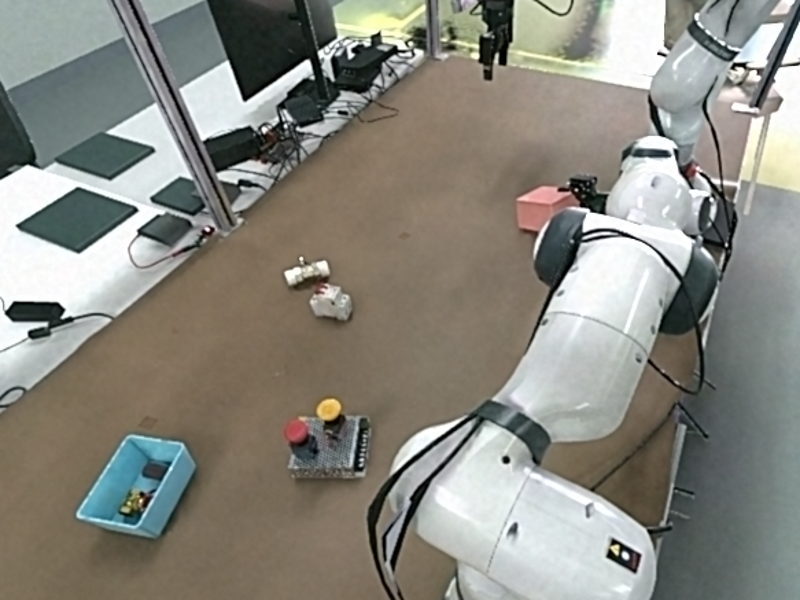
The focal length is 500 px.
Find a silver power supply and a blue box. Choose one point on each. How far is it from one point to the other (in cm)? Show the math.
Silver power supply: at (357, 438), depth: about 89.2 cm
Blue box: at (162, 505), depth: about 81.7 cm
Offset in the image plane: about 31.5 cm
Depth offset = 89.2 - 81.7 = 7.5 cm
Total distance = sqrt(offset in the image plane^2 + depth offset^2) = sqrt(31.5^2 + 7.5^2) = 32.4 cm
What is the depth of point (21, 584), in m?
0.782
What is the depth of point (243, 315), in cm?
113.2
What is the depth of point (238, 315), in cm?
113.2
